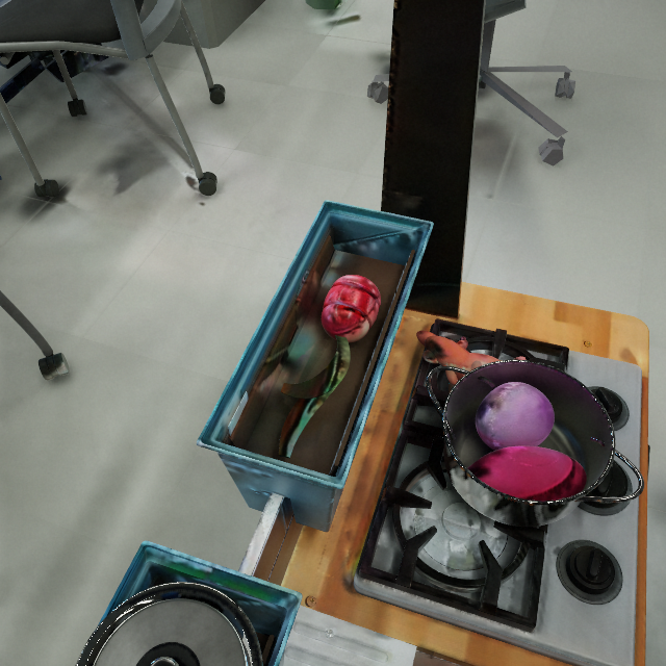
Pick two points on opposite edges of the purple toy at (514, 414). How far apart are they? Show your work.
True size ≈ 6.3 cm
Endpoints: (475, 418), (553, 411)
Size in the image = √((553 - 475)² + (418 - 411)²) = 78 px
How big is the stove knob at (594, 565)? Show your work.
True size ≈ 3.6 cm
Endpoints: (575, 585), (606, 554)
Size in the image = √((606 - 575)² + (585 - 554)²) = 44 px
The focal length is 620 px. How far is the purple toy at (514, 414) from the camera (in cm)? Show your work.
Depth = focal length · true size / size in the image = 620 · 6.3 / 78 = 50.1 cm
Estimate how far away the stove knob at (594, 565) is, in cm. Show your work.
Depth = focal length · true size / size in the image = 620 · 3.6 / 44 = 50.7 cm
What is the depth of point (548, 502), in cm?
44.3
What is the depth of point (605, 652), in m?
0.457
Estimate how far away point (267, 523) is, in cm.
44.3
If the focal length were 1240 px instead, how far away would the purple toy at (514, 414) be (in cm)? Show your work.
Depth = focal length · true size / size in the image = 1240 · 6.3 / 78 = 100.2 cm
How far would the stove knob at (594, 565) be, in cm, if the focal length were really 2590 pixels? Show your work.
Depth = focal length · true size / size in the image = 2590 · 3.6 / 44 = 211.9 cm
